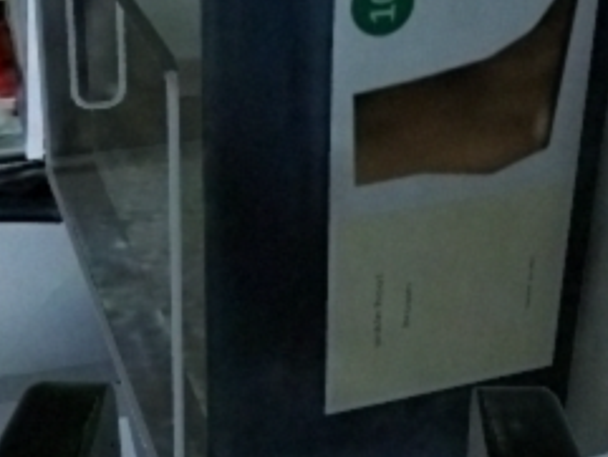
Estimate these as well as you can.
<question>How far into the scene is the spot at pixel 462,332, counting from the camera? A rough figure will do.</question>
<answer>About 36 cm</answer>
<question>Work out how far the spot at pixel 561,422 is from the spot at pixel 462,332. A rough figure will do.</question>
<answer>About 26 cm</answer>
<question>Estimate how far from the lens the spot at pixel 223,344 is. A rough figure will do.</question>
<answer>About 33 cm</answer>
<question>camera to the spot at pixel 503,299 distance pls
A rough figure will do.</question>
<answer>About 36 cm</answer>
